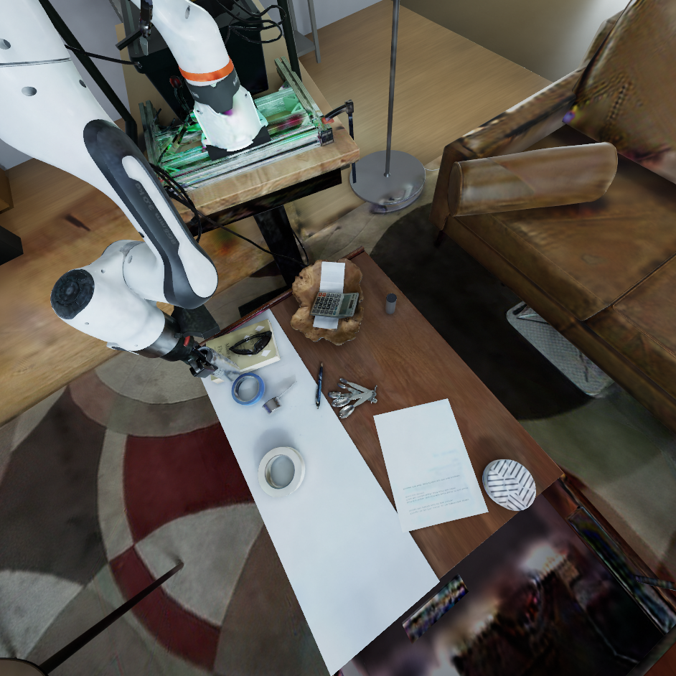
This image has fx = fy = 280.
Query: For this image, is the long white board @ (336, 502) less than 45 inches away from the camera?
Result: yes
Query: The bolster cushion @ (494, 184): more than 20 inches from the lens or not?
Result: yes
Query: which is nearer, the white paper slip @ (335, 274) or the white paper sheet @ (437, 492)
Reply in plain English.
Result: The white paper sheet is in front.
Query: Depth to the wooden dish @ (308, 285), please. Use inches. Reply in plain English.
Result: About 37.0 inches.
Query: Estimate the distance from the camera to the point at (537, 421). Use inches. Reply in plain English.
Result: The depth is 43.6 inches.
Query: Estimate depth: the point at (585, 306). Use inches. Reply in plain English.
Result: Its depth is about 35.7 inches.
